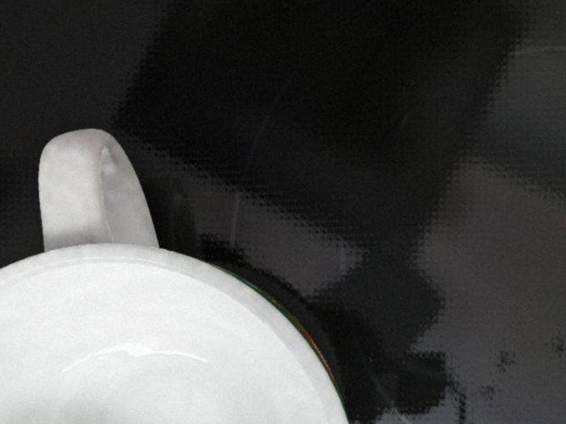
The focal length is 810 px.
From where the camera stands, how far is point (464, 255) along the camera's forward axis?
281 millimetres

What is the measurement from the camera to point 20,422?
0.264 m

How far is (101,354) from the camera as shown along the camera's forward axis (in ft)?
0.898

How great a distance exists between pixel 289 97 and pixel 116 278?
90 mm

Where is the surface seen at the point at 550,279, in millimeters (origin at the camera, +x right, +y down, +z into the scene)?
(93, 23, 278)

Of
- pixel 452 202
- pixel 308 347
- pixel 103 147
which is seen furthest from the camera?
pixel 452 202

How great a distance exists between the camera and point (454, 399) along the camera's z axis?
0.277m

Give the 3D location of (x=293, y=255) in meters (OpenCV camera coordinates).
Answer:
(0.004, 0.015, 0.284)

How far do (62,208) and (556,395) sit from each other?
0.176m

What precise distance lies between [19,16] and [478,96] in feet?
0.548

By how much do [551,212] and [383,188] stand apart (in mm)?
59

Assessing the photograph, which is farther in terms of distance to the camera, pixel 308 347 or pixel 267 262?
pixel 267 262

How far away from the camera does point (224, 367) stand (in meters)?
0.273

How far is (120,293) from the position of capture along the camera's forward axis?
0.862ft

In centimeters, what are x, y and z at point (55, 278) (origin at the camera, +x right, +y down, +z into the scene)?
(-6.0, 1.8, 21.6)

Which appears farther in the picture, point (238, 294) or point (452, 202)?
point (452, 202)

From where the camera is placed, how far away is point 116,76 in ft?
0.962

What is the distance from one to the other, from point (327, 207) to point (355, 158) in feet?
0.065

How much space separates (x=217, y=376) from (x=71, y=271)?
0.080 meters

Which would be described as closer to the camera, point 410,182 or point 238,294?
point 238,294

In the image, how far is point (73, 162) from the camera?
21.4cm

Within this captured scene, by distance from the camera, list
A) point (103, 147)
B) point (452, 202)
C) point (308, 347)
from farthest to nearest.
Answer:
1. point (452, 202)
2. point (103, 147)
3. point (308, 347)

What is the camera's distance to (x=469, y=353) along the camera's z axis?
0.278m
